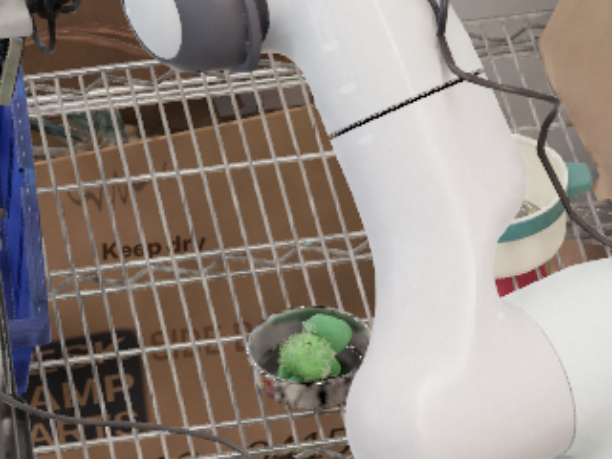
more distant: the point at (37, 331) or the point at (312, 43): point at (37, 331)
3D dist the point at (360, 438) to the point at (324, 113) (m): 0.21
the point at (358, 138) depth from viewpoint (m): 3.53
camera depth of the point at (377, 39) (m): 3.52
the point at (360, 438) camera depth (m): 3.51
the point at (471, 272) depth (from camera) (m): 3.51
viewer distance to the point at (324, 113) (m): 3.55
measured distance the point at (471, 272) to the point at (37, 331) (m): 0.76
